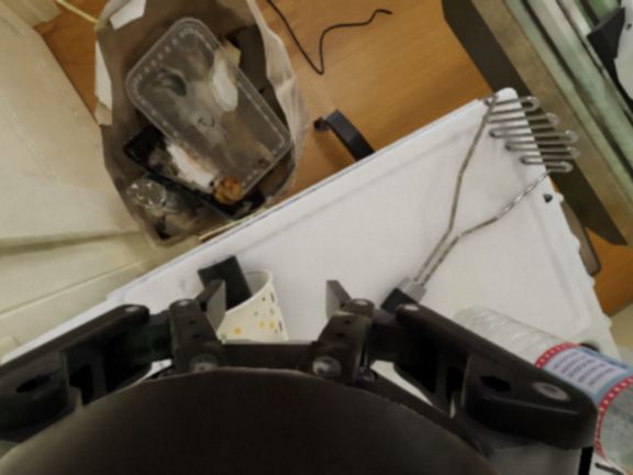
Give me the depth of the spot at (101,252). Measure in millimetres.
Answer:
396 millimetres.
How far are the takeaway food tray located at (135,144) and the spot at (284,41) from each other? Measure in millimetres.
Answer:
1089 millimetres.
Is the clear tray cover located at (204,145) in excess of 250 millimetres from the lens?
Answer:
Yes.
